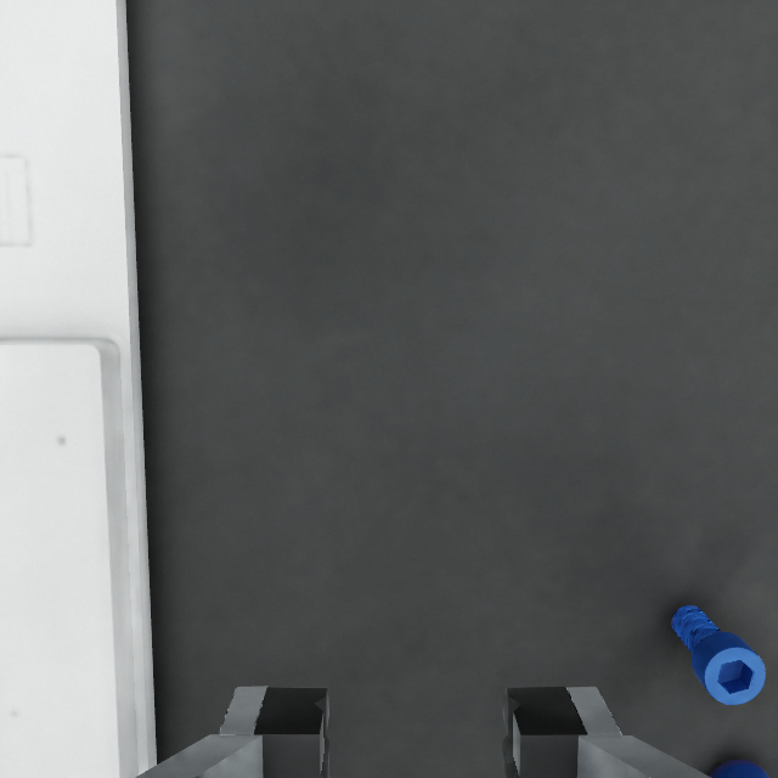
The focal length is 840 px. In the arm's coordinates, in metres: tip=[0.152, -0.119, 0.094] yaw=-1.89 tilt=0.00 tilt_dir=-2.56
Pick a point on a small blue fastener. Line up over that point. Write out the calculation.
Small blue fastener: pixel (728, 670)
Spot straight below the gripper: (406, 582)
Offset right in the picture ≈ 0.069 m
Offset up in the picture ≈ -0.010 m
Picture right, in the arm's axes = (cos(yaw), sin(yaw)) = (cos(-1.89), sin(-1.89)) = (-0.314, -0.949)
Picture up, in the arm's axes = (-sin(yaw), cos(yaw)) = (0.949, -0.314)
Move = offset right * picture right + offset up * picture up = 0.069 * (-0.314, -0.949) + (-0.010) * (0.949, -0.314) = (-0.031, -0.062) m
Goal = tip + move = (0.152, -0.119) + (-0.031, -0.062) = (0.121, -0.181) m
Length of the move = sqrt((-0.031)^2 + (-0.062)^2) = 0.069 m
Lined up to begin with (within 0.02 m)? 0.069 >= 0.02, so no
